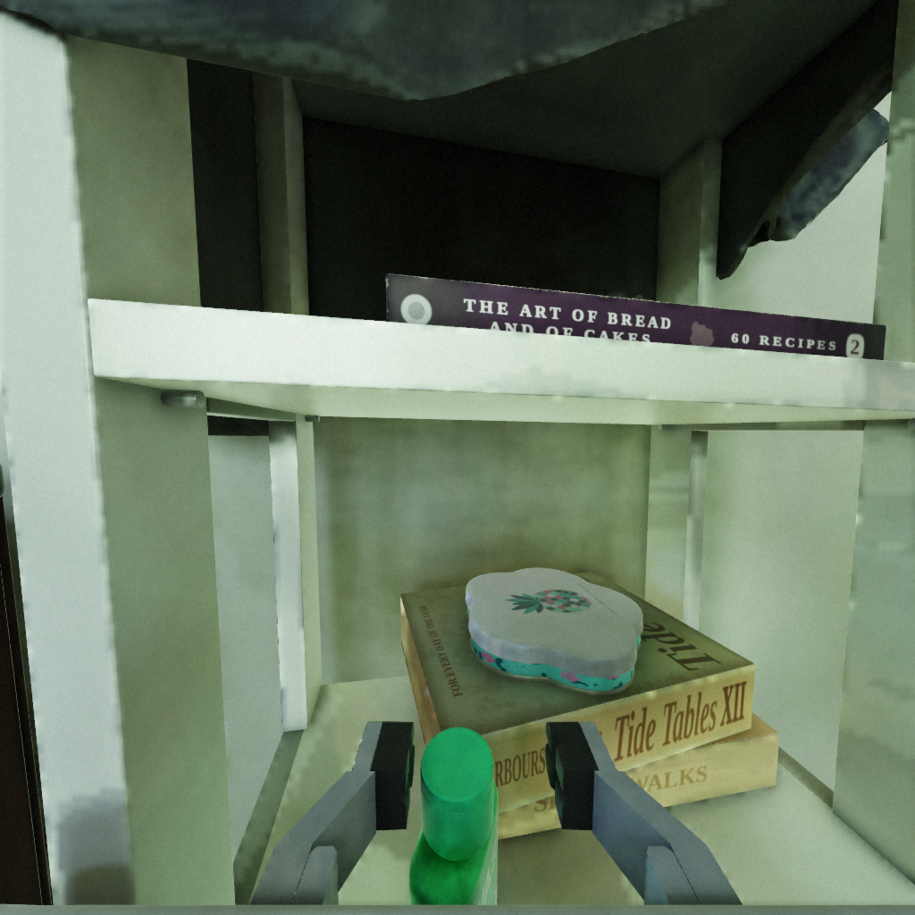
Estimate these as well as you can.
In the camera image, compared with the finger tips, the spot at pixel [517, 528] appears higher.
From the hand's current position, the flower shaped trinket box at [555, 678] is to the right.
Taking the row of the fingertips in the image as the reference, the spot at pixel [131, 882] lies below it.
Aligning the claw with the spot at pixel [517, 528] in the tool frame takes 2in right and 0in up.
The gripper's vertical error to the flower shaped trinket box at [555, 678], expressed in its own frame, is 1in down.
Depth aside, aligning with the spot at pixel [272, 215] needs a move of 5in left and 9in up.
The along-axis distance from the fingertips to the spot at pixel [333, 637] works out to 8in.
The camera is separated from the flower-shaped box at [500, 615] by 8in.
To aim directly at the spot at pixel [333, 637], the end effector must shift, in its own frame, down.
